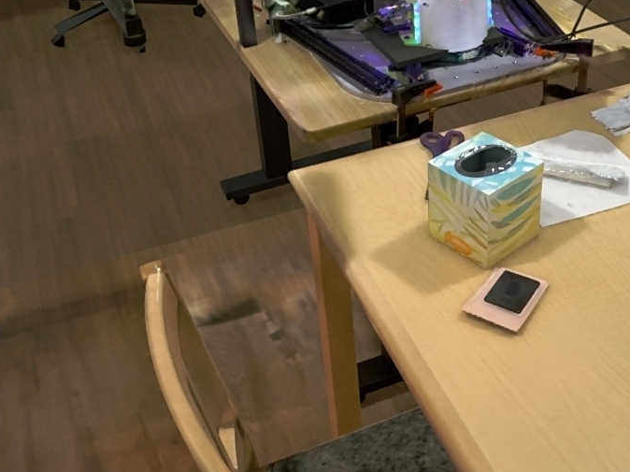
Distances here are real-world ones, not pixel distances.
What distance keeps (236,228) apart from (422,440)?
4.485ft

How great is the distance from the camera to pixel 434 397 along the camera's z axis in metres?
1.09

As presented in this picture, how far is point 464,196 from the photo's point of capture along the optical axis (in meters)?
1.22

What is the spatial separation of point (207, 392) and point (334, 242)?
0.28 metres

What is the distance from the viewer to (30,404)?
218.8 centimetres

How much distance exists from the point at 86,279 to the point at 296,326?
628mm

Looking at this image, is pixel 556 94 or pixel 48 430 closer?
pixel 556 94

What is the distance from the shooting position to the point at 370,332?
2.28 meters

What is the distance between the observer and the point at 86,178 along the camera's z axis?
293.7cm

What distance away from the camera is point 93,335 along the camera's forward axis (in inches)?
92.84

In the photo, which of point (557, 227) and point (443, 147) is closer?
point (557, 227)

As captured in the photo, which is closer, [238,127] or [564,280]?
[564,280]

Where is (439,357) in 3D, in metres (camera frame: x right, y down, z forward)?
(0.154, 0.149, 1.136)

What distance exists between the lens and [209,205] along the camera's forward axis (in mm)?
2768

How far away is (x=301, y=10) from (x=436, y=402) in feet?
3.53

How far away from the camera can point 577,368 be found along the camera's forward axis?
3.619ft

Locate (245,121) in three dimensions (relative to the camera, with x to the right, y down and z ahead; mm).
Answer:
(-239, -392, 3141)
